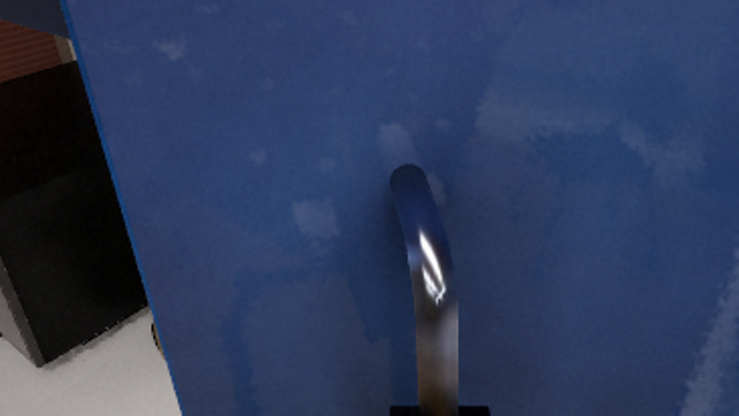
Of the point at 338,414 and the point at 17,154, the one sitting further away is the point at 17,154.
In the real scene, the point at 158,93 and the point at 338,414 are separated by 86 mm, point to point.
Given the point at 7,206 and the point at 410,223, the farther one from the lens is the point at 7,206.
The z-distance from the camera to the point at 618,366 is 154 mm.
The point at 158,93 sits 105 mm from the camera.
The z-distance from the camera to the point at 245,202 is 118 mm.
